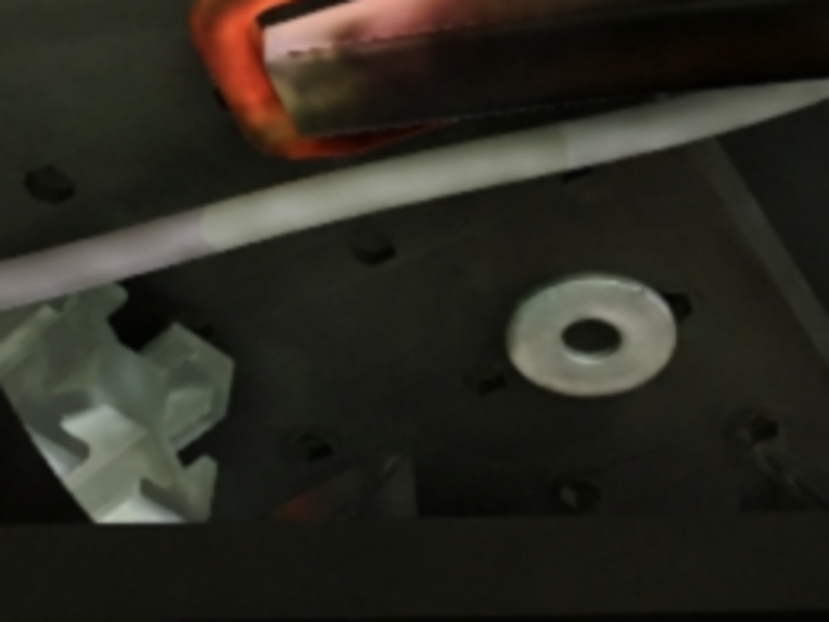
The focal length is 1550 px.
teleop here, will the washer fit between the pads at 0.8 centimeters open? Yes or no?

no

